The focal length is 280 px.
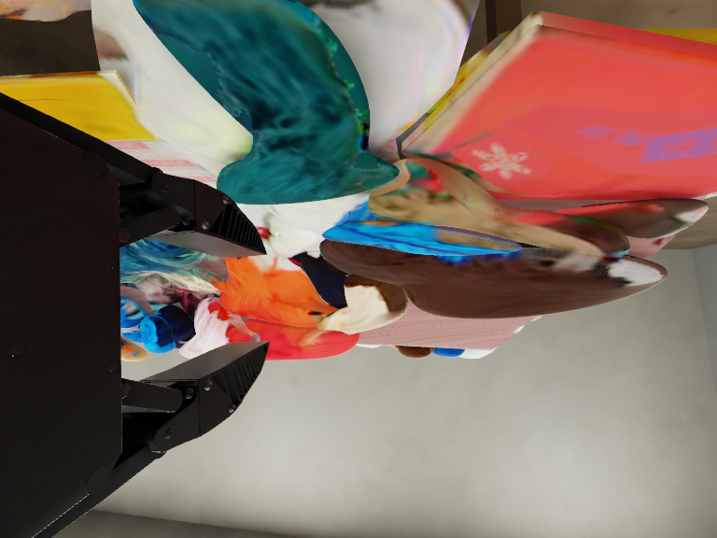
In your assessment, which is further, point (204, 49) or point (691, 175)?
point (691, 175)

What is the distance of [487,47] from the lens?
17.0cm

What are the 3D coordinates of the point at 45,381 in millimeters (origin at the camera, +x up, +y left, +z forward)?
(-22, 60, 54)

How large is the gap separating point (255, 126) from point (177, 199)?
0.448ft

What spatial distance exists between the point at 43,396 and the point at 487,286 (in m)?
0.426

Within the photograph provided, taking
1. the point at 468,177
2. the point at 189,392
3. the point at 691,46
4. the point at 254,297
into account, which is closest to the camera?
the point at 189,392

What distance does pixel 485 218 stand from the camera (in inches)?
11.91

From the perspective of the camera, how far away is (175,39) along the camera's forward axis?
0.166 m

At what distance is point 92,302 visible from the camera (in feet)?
0.207

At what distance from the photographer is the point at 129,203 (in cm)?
10.1

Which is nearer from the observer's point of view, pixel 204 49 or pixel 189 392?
pixel 189 392

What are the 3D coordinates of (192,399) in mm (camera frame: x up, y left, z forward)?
(-50, 64, 109)

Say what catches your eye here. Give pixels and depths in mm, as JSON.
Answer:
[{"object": "coral-red yarn skein", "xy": [301, 337], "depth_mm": 549}, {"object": "large dark green hank", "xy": [290, 53], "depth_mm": 160}]

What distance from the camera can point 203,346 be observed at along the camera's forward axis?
1.947ft

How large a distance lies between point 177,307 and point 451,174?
62.0 centimetres

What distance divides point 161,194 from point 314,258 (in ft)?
1.285

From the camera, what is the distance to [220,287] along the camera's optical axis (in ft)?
1.833

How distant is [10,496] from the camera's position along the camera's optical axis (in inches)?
1.90
